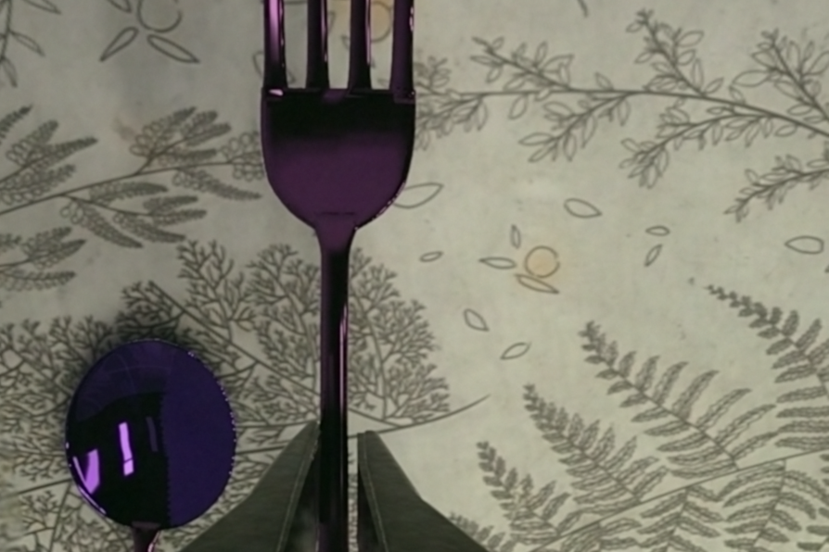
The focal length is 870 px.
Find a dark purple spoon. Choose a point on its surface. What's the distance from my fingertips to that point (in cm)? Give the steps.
Where the fingertips would meet: at (332, 420), depth ≈ 14.4 cm
Dark purple spoon: at (154, 428), depth ≈ 20.4 cm
Ahead = object depth − fingertip depth = 20.4 − 14.4 = 6.0 cm
Right of the fingertips ≈ -4.3 cm
Down from the fingertips ≈ 0.7 cm
Total distance = √(ahead² + right² + down²) = √(6.0² + (-4.3)² + 0.7²) = 7.4 cm
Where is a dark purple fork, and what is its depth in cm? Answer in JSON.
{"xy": [363, 171], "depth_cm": 13.5}
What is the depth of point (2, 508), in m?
0.212
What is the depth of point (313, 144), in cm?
13.5
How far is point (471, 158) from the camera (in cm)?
18.5
